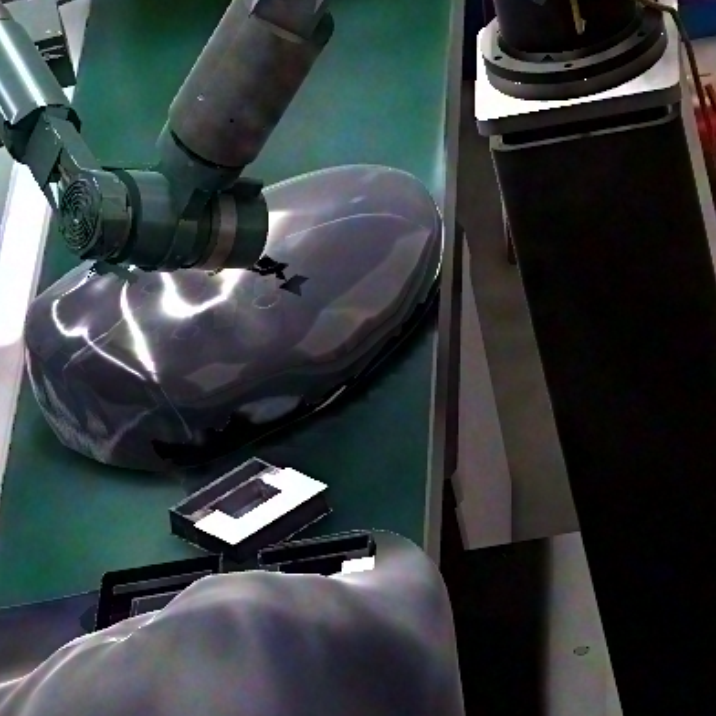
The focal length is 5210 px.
the surface at (404, 88) depth value ... 14 feet
the surface at (0, 17) depth value ... 12 feet
the surface at (39, 585) depth value ... 12 feet
the surface at (114, 490) depth value ... 13 feet
the surface at (232, 121) depth value ... 11 feet
the surface at (612, 81) depth value ... 12 feet
depth at the surface at (201, 167) ... 11 feet
